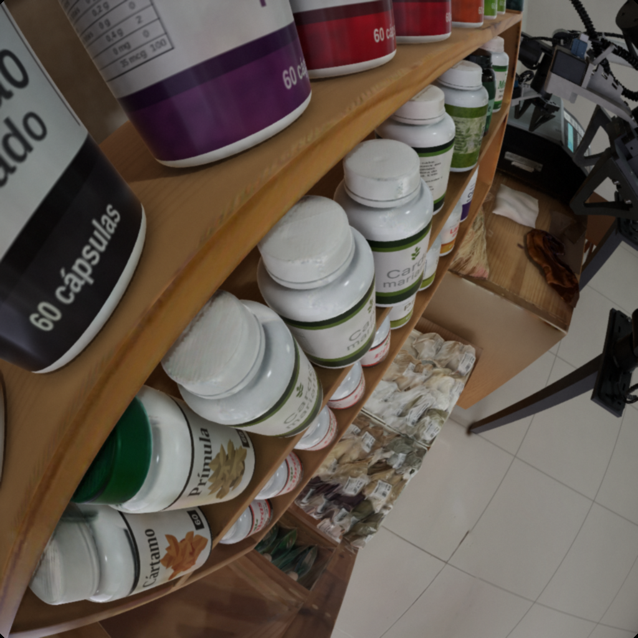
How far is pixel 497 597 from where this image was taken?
2.983ft

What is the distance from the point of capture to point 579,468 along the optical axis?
1.100 metres

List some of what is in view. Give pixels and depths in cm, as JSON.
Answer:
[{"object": "white cloth", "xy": [510, 205], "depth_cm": 71.1}, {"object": "dark purple-brown bag", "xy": [343, 509], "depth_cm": 66.6}, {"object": "white supplement bottle", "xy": [241, 344], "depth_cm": 11.1}, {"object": "pale beige bag", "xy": [460, 364], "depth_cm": 78.0}, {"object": "brown rag", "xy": [536, 242], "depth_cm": 62.1}]

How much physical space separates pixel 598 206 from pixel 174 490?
371mm

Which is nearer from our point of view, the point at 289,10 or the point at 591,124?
the point at 289,10

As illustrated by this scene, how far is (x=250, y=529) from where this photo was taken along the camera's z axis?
10.73 inches

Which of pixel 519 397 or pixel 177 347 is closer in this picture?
pixel 177 347

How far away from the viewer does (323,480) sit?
2.402 ft

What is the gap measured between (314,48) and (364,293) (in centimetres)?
11.4

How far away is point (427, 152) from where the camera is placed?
197 mm

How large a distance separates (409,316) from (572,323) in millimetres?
1772

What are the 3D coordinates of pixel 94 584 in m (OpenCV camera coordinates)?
(-0.104, 0.123, 0.077)

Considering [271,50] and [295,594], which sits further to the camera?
[295,594]

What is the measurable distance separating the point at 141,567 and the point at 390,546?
1512mm

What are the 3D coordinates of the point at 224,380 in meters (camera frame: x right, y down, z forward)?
(-0.036, 0.023, 0.112)

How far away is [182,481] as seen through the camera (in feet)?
0.387

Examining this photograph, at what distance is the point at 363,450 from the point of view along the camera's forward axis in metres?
0.732

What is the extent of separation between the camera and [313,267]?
0.125 meters
